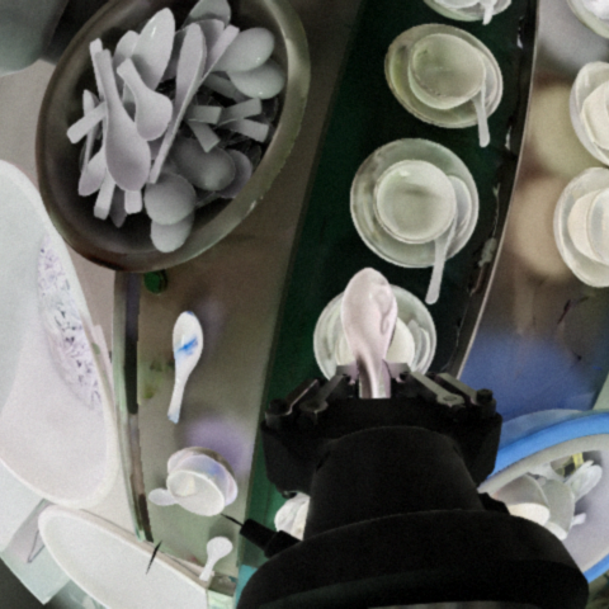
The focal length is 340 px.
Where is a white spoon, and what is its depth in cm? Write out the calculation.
Pixel: (378, 298)
Edge pixels: (343, 333), (394, 333)
Apparent size = 394 - 343 = 51 px
Physical size ≈ 3.3 cm
Distance = focal length × physical size / apparent size = 340 × 3.3 / 51 = 22.0 cm
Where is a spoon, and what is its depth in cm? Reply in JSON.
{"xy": [127, 170], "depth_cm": 20.4}
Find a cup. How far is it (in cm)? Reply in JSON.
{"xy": [421, 208], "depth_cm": 31.7}
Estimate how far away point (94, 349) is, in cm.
53.0
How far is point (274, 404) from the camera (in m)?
0.12
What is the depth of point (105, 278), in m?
0.63
